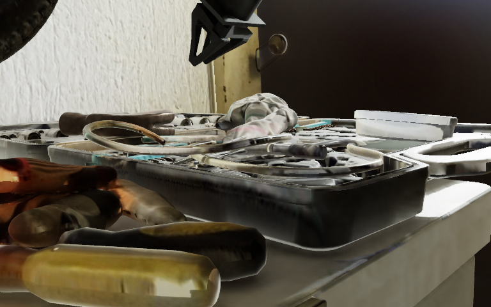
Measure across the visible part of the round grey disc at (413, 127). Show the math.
Real size ~ 9.5 cm
Endpoints: (356, 123), (453, 130)
Size in the image = sqrt((453 - 356)**2 + (130 - 123)**2) = 97 px
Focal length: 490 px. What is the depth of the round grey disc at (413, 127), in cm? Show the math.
Distance = focal length * real size / size in the image = 490 * 9.5 / 97 = 48.0 cm
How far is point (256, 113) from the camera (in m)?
0.558
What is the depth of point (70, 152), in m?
0.444
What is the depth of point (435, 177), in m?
0.337
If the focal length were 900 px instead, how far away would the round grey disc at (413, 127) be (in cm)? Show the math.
Distance = focal length * real size / size in the image = 900 * 9.5 / 97 = 88.1 cm
